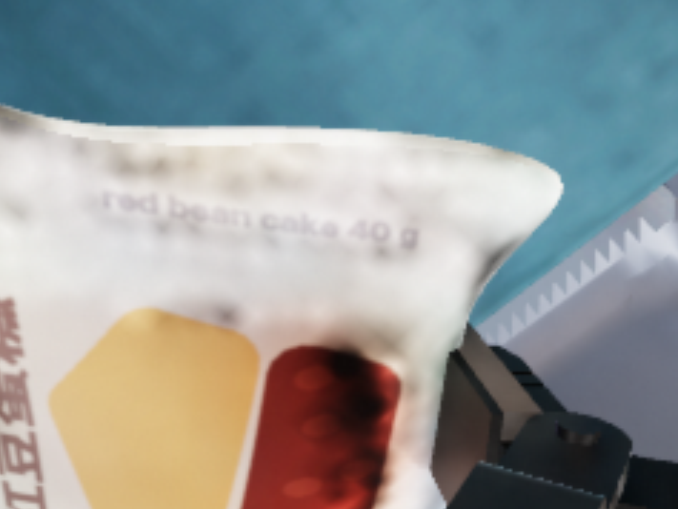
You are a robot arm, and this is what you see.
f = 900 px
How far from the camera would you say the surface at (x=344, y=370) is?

132 mm

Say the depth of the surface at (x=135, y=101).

220 mm

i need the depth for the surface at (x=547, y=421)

115 mm

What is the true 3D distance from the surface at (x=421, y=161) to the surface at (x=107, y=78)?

118 mm

